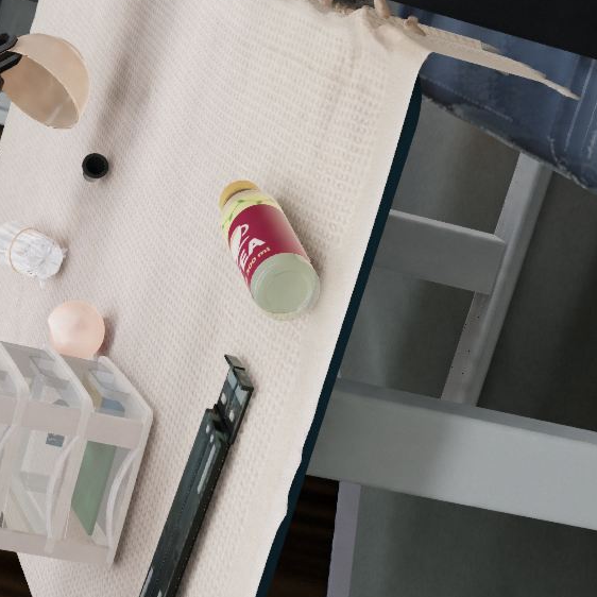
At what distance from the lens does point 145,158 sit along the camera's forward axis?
2.089 meters

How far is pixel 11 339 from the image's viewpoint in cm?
248.1

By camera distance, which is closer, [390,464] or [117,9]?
[390,464]

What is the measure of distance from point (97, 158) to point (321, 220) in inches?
26.85

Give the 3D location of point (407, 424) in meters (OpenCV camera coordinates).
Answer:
(0.095, 0.110, 1.737)

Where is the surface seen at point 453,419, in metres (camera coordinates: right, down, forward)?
(0.135, 0.106, 1.749)

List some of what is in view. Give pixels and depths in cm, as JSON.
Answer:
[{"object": "bottle", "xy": [255, 226], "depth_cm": 158.2}, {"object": "black folded stand", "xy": [217, 428], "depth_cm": 166.9}, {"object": "pink ball", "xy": [69, 319], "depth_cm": 205.1}, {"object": "beige bowl", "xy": [46, 90], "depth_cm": 219.8}]

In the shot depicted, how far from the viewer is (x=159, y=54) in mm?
2120

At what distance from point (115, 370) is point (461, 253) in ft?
3.060

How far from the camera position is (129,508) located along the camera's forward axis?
6.222ft

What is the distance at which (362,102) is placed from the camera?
1.552m

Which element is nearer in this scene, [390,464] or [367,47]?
[367,47]

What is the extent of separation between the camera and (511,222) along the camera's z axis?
9.333 ft

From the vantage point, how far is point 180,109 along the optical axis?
2.008 metres

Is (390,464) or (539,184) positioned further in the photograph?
(539,184)

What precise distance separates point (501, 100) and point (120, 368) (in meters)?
0.509

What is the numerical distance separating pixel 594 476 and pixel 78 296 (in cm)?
67.9

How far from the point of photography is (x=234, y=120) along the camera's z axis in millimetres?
1842
